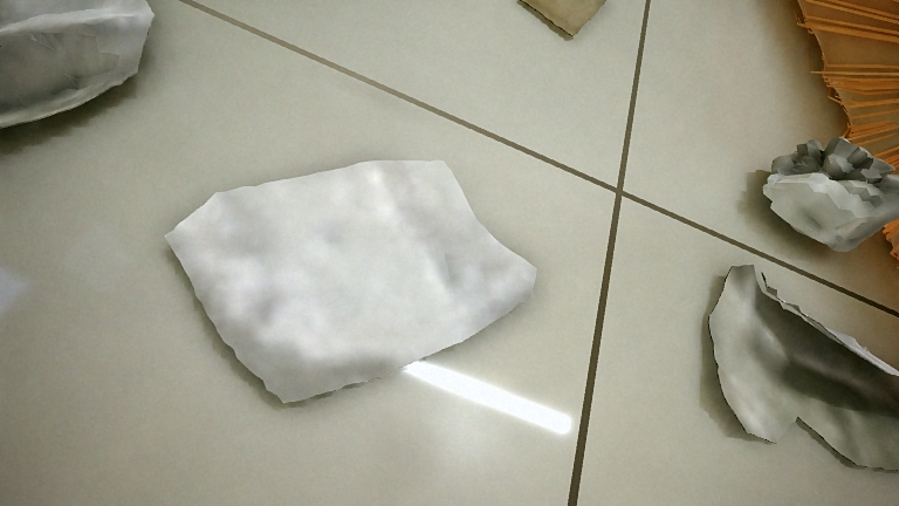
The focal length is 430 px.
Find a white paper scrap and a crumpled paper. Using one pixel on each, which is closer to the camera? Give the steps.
White paper scrap: pixel (340, 267), depth ≈ 13.9 cm
Crumpled paper: pixel (835, 389), depth ≈ 17.2 cm
Depths: 13.9 < 17.2
Closer to the camera: white paper scrap
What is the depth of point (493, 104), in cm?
19.2
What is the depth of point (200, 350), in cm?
12.2
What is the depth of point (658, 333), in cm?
16.4
